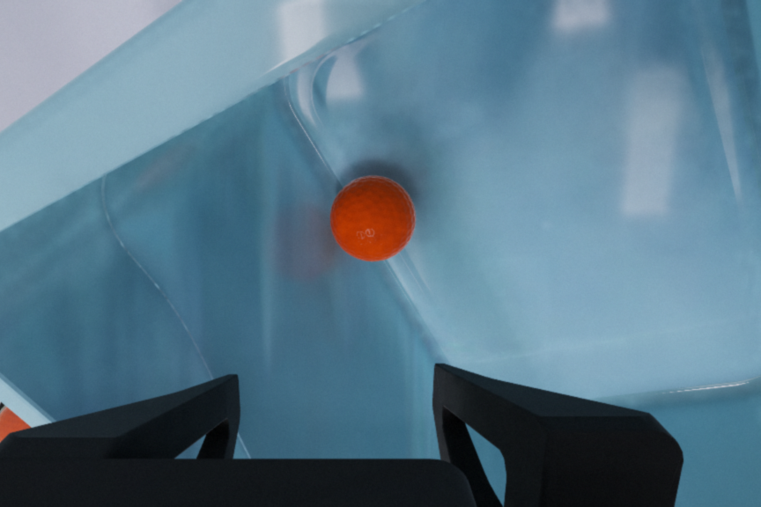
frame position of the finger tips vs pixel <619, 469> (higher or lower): higher
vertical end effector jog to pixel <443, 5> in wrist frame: 11.8cm up
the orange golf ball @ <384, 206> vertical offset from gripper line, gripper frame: 3.3cm up
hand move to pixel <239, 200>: 4.3cm to the left; 4.0cm up; 8.8cm forward
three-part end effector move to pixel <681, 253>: 16.7cm to the right; 0.8cm up; 11.4cm forward
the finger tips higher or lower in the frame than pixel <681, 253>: lower
